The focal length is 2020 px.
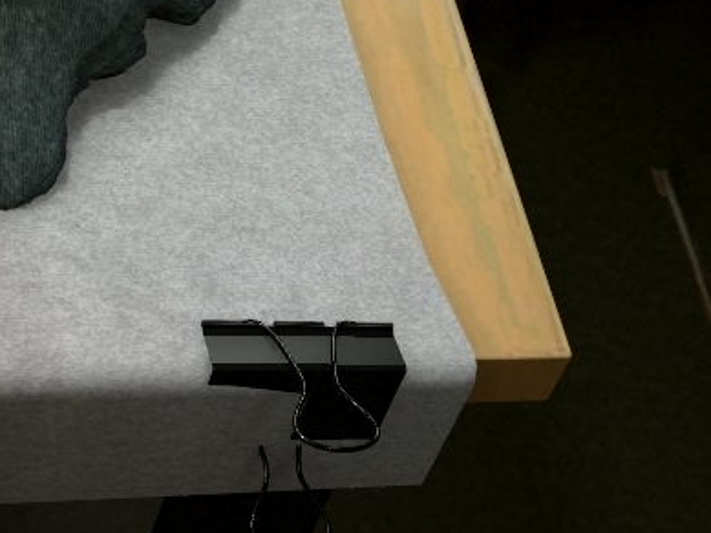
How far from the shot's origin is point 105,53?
0.74 meters

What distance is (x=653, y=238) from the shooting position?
1.90 meters

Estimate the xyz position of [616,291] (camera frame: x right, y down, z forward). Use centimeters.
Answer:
(23.8, 2.2, 183.7)

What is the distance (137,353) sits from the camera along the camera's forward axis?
0.68 meters

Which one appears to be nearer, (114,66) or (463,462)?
(114,66)

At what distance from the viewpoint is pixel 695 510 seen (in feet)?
5.55

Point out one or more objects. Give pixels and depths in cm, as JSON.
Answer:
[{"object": "binder clip", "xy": [295, 356], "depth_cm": 69.2}]

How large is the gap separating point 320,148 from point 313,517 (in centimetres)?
17.1

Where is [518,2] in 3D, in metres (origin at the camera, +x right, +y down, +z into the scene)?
(0.162, -0.262, 2.007)

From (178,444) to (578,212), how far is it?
122.1 cm

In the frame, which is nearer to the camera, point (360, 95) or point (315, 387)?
point (315, 387)

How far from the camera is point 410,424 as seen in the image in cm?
73.0

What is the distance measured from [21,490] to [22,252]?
8.3cm

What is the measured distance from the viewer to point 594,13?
208.1cm

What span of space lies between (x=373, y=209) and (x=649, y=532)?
3.180ft

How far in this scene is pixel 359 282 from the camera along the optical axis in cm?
72.8

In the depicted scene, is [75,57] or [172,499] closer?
[75,57]

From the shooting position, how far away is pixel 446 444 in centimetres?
166.4
